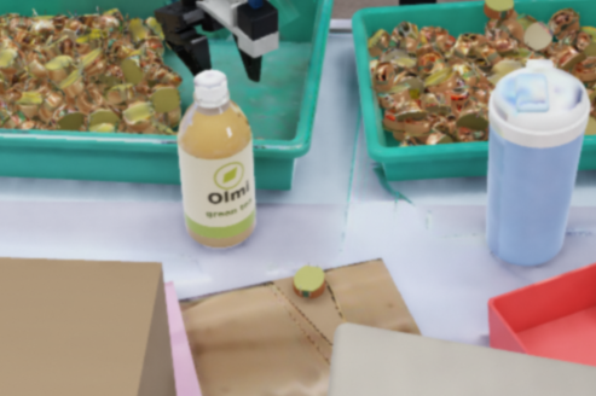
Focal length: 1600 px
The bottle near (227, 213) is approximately 0.2ft in width.
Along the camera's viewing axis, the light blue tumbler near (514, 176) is 4.7ft out.
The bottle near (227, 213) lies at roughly 5.1ft from the camera.
